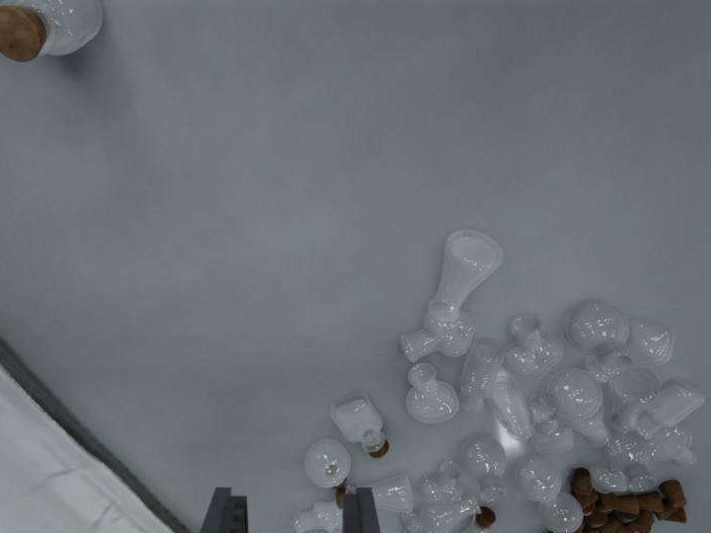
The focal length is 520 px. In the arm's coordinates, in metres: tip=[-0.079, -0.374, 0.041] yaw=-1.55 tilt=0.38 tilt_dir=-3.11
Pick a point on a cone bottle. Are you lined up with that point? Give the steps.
Cone bottle: pixel (463, 252)
Going straight down, the gripper lands at: (301, 317)
Offset right in the image ≈ 0.046 m
Offset up in the image ≈ 0.034 m
Image right, in the arm's axes = (cos(yaw), sin(yaw)) = (cos(-1.55), sin(-1.55)) = (0.021, -1.000)
Image up, in the arm's axes = (-sin(yaw), cos(yaw)) = (1.000, 0.021)
Move = offset right × image right + offset up × image up = 0.046 × (0.021, -1.000) + 0.034 × (1.000, 0.021) = (0.035, -0.045) m
Goal = tip + move = (-0.079, -0.374) + (0.035, -0.045) = (-0.044, -0.419) m
Distance to move = √(0.035² + (-0.045)²) = 0.057 m
Lined up (within 0.02 m)? 0.057 ≥ 0.02, so no
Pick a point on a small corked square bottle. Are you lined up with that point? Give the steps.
Small corked square bottle: pixel (352, 415)
Going straight down, the gripper lands at: (301, 317)
Offset right in the image ≈ 0.018 m
Offset up in the image ≈ -0.042 m
Image right, in the arm's axes = (cos(yaw), sin(yaw)) = (cos(-1.55), sin(-1.55)) = (0.021, -1.000)
Image up, in the arm's axes = (-sin(yaw), cos(yaw)) = (1.000, 0.021)
Move = offset right × image right + offset up × image up = 0.018 × (0.021, -1.000) + (-0.042) × (1.000, 0.021) = (-0.042, -0.019) m
Goal = tip + move = (-0.079, -0.374) + (-0.042, -0.019) = (-0.121, -0.393) m
Distance to move = √((-0.042)² + (-0.019)²) = 0.046 m
Lined up (within 0.02 m)? 0.046 ≥ 0.02, so no
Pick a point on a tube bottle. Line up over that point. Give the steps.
Tube bottle: pixel (514, 416)
Going straight down, the gripper lands at: (301, 317)
Offset right in the image ≈ 0.076 m
Offset up in the image ≈ -0.040 m
Image right, in the arm's axes = (cos(yaw), sin(yaw)) = (cos(-1.55), sin(-1.55)) = (0.021, -1.000)
Image up, in the arm's axes = (-sin(yaw), cos(yaw)) = (1.000, 0.021)
Move = offset right × image right + offset up × image up = 0.076 × (0.021, -1.000) + (-0.040) × (1.000, 0.021) = (-0.038, -0.077) m
Goal = tip + move = (-0.079, -0.374) + (-0.038, -0.077) = (-0.117, -0.451) m
Distance to move = √((-0.038)² + (-0.077)²) = 0.086 m
Lined up before moving (within 0.02 m)? 0.086 ≥ 0.02, so no
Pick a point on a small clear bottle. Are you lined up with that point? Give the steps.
Small clear bottle: pixel (445, 513)
Going straight down, the gripper lands at: (301, 317)
Offset right in the image ≈ 0.063 m
Offset up in the image ≈ -0.111 m
Image right, in the arm's axes = (cos(yaw), sin(yaw)) = (cos(-1.55), sin(-1.55)) = (0.021, -1.000)
Image up, in the arm's axes = (-sin(yaw), cos(yaw)) = (1.000, 0.021)
Move = offset right × image right + offset up × image up = 0.063 × (0.021, -1.000) + (-0.111) × (1.000, 0.021) = (-0.110, -0.065) m
Goal = tip + move = (-0.079, -0.374) + (-0.110, -0.065) = (-0.189, -0.439) m
Distance to move = √((-0.110)² + (-0.065)²) = 0.128 m
Lined up (within 0.02 m)? 0.128 ≥ 0.02, so no
